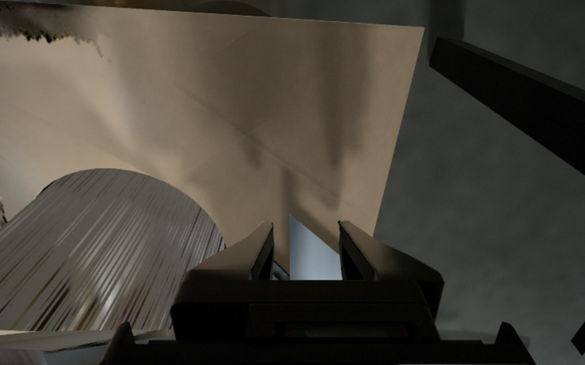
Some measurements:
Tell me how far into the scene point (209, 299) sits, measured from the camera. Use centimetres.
~10 cm

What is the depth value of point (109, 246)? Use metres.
~0.16 m

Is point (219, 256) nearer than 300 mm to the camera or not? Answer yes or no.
Yes

